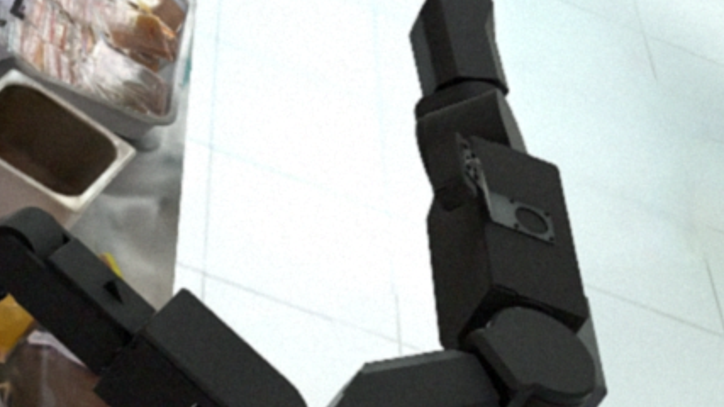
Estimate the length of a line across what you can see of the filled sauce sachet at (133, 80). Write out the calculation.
Physical span ≈ 9.9 cm
Opposite edges: (98, 58), (166, 100)
Span in pixels = √((166 - 98)² + (100 - 58)²) = 80 px
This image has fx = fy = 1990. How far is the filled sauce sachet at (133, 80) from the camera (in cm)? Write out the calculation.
Depth = focal length · physical span / span in pixels = 1990 · 9.9 / 80 = 246.3 cm
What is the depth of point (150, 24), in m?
2.55
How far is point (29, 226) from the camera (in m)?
1.76
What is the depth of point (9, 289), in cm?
175.5
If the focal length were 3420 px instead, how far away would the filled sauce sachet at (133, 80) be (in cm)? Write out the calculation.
Depth = focal length · physical span / span in pixels = 3420 · 9.9 / 80 = 423.2 cm
